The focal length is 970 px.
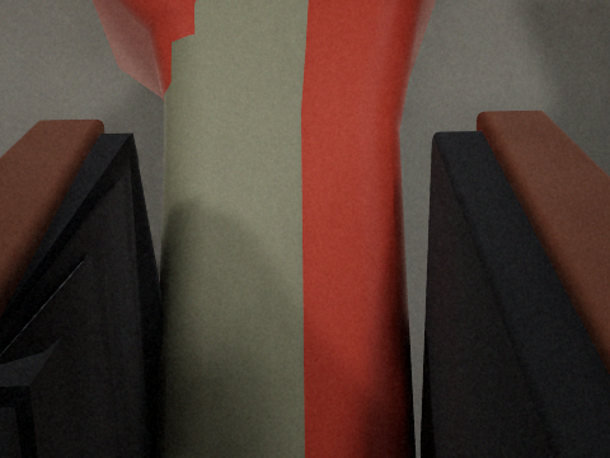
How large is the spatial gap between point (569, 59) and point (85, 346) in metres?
0.11

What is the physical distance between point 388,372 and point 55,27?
3.66 inches

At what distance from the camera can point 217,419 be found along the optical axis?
6.1 cm

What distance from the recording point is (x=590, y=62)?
5.37 inches

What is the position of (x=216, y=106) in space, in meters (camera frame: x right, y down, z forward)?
(-0.006, -0.009, 0.069)

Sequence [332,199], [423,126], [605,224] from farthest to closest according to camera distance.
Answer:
[423,126] → [332,199] → [605,224]

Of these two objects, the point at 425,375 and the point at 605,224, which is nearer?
the point at 605,224

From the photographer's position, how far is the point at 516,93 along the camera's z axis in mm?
134

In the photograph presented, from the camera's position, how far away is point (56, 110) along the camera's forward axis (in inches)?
5.19

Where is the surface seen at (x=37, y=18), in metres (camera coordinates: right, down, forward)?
(-0.038, -0.030, 0.138)

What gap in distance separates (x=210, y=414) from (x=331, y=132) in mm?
21

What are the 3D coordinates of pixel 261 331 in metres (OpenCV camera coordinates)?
(-0.003, 0.007, 0.063)

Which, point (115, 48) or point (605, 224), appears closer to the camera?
point (605, 224)

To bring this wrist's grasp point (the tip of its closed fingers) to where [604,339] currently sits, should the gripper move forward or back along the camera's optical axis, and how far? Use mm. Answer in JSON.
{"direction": "back", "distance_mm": 30}

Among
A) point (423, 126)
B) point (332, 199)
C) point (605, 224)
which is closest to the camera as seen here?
point (605, 224)

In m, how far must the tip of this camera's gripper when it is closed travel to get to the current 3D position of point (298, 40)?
0.02

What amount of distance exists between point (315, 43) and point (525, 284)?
3.4cm

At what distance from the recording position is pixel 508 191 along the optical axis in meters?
0.05

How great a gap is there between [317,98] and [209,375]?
21mm

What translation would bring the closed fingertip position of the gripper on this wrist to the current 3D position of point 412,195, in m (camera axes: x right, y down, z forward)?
(0.015, -0.010, 0.061)

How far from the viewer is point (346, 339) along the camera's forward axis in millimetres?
63

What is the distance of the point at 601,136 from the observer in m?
0.13

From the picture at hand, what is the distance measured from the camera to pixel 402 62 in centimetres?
7.2

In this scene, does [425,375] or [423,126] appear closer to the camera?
[425,375]

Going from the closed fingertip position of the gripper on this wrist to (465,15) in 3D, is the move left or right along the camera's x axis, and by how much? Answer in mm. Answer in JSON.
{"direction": "right", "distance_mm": 24}

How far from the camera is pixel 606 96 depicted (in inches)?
5.29
